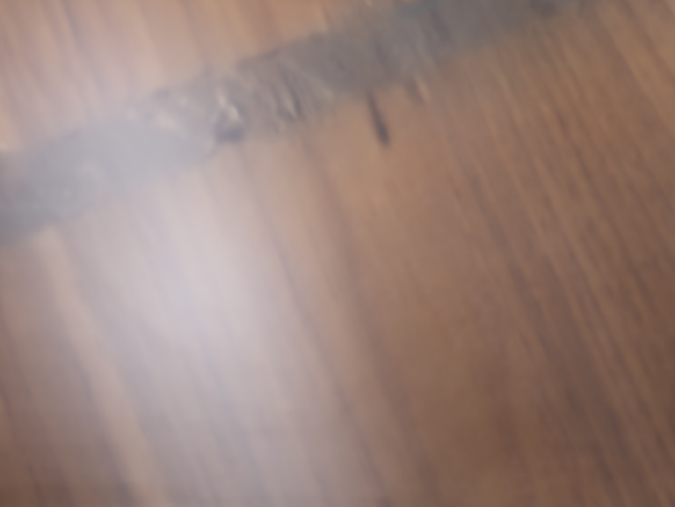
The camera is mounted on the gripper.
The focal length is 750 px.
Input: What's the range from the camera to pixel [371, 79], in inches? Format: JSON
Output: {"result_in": 7.1}
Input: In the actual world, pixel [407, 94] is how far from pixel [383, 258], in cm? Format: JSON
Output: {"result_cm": 4.0}
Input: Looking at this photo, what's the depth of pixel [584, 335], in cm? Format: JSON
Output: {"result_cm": 17.8}
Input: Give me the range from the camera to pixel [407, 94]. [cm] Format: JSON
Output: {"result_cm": 18.0}
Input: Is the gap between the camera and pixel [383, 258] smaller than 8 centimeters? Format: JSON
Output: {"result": false}
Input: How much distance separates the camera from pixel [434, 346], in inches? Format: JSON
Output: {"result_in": 6.9}
